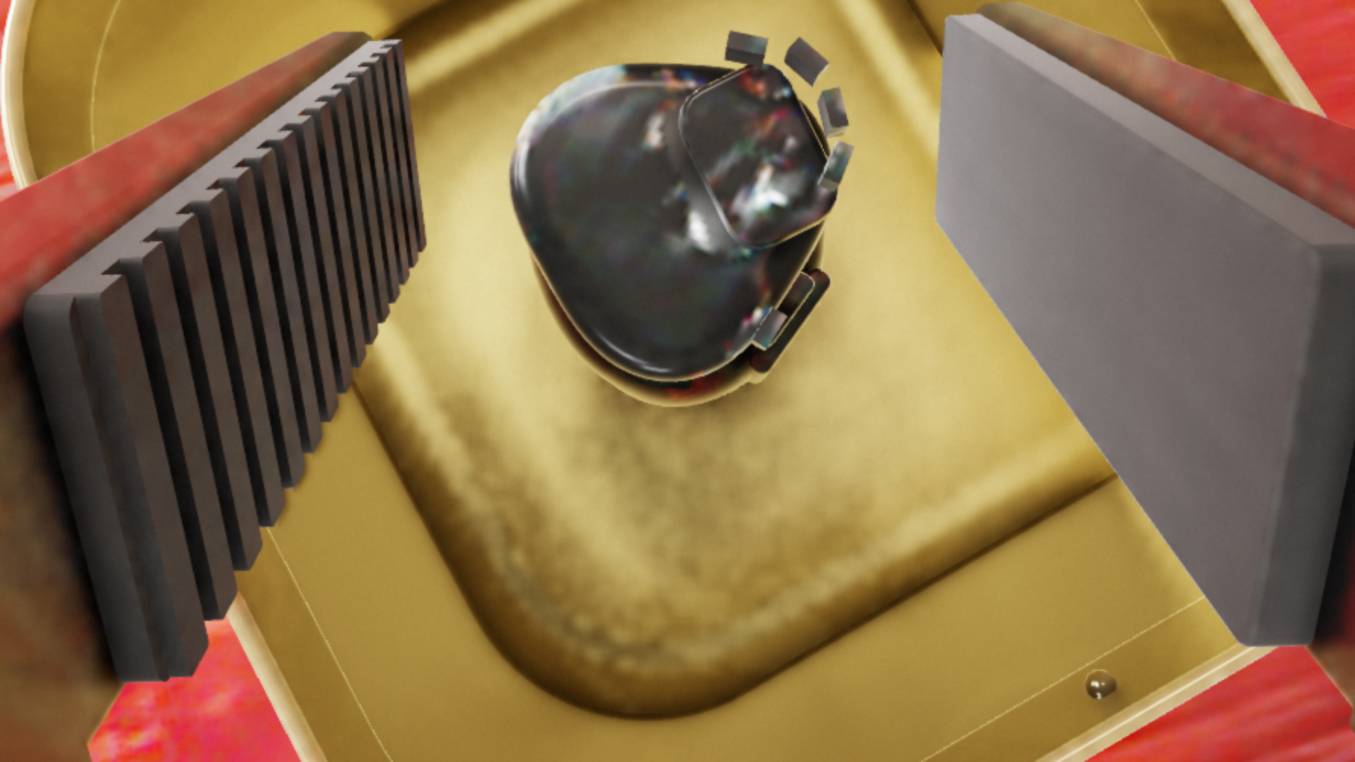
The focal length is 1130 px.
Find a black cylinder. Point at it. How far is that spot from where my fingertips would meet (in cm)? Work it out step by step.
Where the fingertips would meet: pixel (675, 125), depth: about 11.1 cm
Black cylinder: pixel (660, 283), depth: about 13.5 cm
Ahead = object depth - fingertip depth = 13.5 - 11.1 = 2.4 cm
Right of the fingertips: about -0.1 cm
Down from the fingertips: about 1.6 cm
Total distance = sqrt(ahead^2 + right^2 + down^2) = sqrt(2.4^2 + (-0.1)^2 + 1.6^2) = 2.9 cm
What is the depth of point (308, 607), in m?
0.136
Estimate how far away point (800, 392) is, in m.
0.209
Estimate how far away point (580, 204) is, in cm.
13.5
